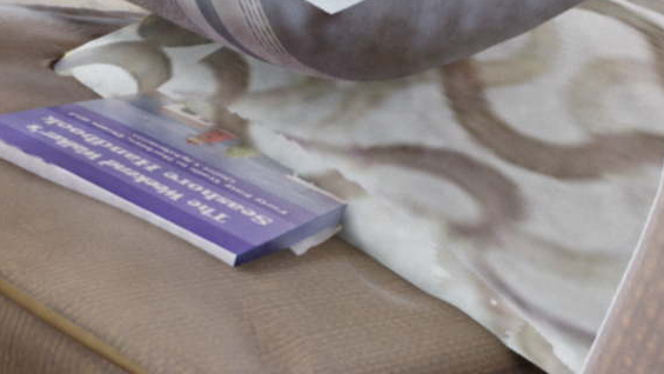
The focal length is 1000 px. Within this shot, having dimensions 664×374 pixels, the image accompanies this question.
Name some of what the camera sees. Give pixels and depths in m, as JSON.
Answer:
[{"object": "purple book", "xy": [166, 167], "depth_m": 0.491}]

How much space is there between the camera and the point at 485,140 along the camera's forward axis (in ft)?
1.716

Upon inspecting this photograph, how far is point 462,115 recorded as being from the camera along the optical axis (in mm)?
536

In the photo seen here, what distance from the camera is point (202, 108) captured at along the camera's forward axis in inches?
23.21

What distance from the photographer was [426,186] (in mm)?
512

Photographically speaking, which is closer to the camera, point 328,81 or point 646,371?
point 646,371

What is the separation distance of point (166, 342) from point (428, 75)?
27.1 centimetres

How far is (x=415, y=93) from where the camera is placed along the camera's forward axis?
553mm

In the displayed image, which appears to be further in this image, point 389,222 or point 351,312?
point 389,222

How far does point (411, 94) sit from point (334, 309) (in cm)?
17.3

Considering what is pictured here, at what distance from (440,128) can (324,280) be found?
0.419ft

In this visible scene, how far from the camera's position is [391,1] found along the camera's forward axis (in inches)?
15.23

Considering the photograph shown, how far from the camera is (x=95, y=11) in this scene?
837 mm

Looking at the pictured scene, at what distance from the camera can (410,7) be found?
398 mm

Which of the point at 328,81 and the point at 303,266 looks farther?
the point at 328,81

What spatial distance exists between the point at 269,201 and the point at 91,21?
0.350 meters

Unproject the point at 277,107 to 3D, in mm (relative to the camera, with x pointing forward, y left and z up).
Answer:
(571, 31, 45)

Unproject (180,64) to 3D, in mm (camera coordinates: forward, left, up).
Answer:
(622, 94, 76)
